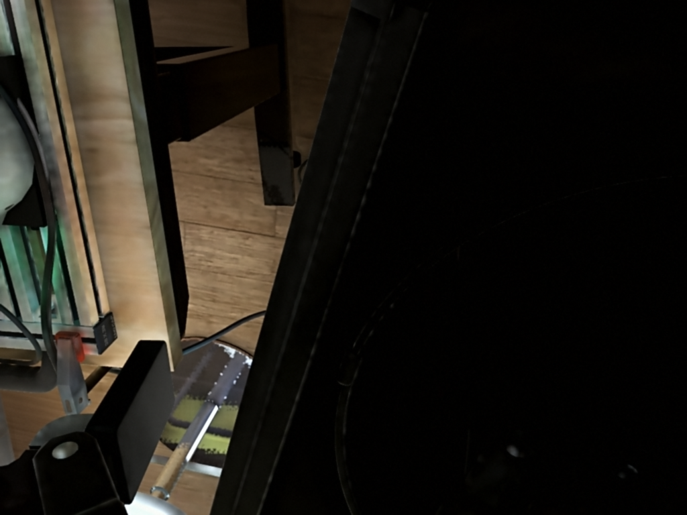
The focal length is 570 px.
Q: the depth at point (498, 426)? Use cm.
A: 12.0
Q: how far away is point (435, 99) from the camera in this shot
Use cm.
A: 10.2
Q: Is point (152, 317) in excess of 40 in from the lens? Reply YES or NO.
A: NO
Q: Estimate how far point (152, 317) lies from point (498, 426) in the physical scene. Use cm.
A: 62.7
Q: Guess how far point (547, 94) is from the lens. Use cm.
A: 10.0
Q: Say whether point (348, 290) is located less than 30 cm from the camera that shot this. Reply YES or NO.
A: YES
